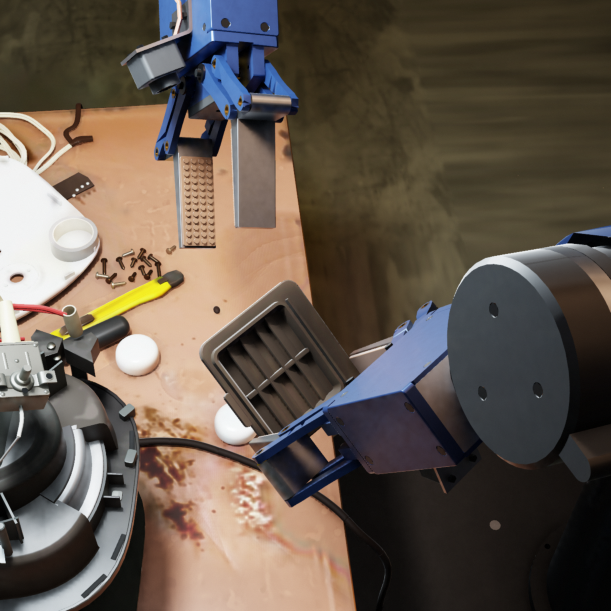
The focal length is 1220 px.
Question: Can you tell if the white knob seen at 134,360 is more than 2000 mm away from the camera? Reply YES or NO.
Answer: NO

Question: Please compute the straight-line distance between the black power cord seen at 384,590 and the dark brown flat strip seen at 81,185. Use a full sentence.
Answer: The estimated distance from the dark brown flat strip seen at 81,185 to the black power cord seen at 384,590 is 501 mm.

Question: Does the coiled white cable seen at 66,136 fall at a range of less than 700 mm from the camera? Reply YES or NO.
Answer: NO

